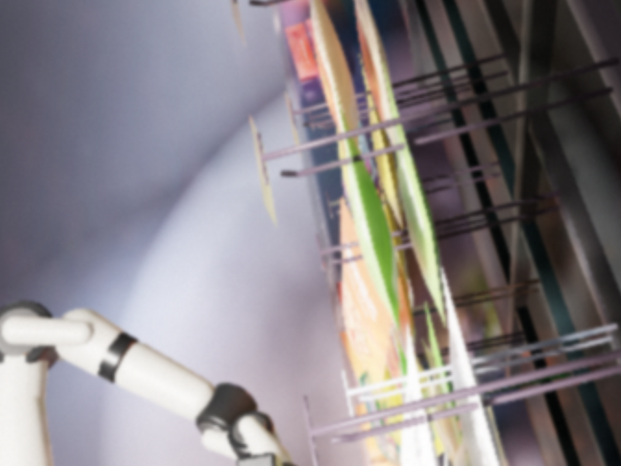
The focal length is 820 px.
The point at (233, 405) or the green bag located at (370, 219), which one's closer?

green bag located at (370, 219)

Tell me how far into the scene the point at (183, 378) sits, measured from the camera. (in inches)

42.0

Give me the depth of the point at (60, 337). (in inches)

41.4

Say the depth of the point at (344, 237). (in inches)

41.4

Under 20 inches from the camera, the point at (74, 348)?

no

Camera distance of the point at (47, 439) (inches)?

40.9

